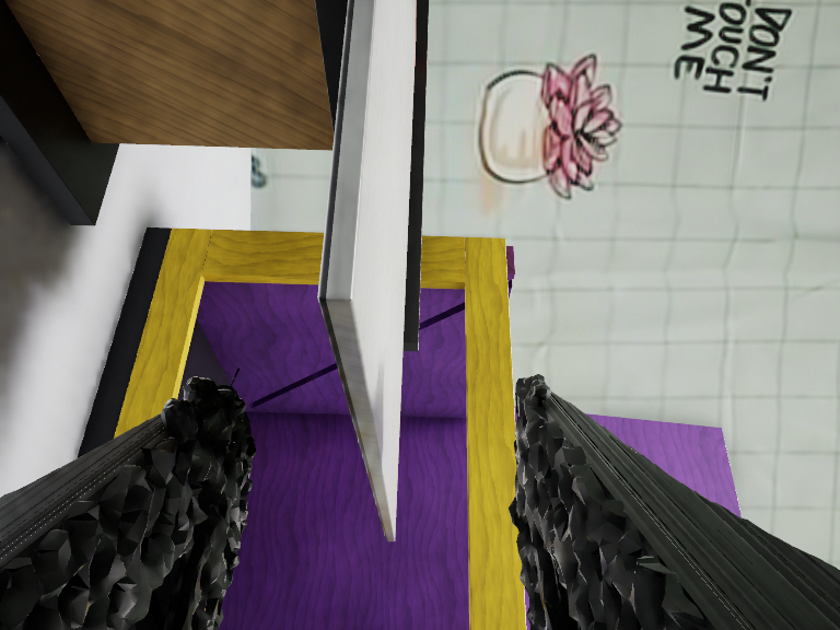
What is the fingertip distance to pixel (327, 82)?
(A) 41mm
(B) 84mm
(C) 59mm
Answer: (C)
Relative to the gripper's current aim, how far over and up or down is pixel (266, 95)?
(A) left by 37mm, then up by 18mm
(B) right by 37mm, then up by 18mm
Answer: (A)
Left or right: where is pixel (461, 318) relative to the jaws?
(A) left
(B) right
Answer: (B)
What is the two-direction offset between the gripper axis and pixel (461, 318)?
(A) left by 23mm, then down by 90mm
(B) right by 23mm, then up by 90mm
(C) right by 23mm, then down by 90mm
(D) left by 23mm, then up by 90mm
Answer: (C)
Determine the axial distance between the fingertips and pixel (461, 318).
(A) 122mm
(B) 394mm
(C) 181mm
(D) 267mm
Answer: (C)
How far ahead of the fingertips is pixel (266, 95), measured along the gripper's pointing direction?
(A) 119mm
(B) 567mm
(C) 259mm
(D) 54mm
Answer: (A)
